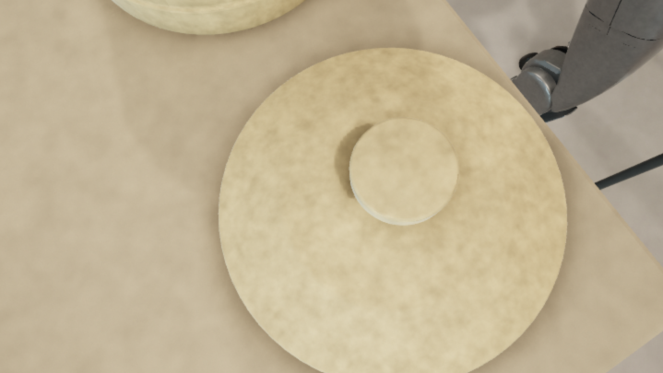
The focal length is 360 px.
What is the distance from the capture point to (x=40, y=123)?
168 millimetres

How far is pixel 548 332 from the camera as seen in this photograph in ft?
0.417

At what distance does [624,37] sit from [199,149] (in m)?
0.483

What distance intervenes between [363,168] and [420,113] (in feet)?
0.163

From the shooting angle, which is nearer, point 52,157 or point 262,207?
point 262,207

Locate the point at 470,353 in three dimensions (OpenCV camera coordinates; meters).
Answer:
(0.049, 0.058, 0.117)

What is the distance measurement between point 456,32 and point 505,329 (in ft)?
0.422

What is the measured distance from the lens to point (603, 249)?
13.4cm

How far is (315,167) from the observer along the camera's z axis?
13.1 centimetres

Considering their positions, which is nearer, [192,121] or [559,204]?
[559,204]

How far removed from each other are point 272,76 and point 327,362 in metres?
0.122

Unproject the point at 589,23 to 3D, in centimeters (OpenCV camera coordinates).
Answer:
(31.4, -19.6, 43.0)

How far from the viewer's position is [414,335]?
4.57 inches

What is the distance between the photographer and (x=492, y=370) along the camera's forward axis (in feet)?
0.411

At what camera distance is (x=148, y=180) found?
157mm

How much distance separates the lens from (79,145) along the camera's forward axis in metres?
0.164

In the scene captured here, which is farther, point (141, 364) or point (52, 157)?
point (52, 157)
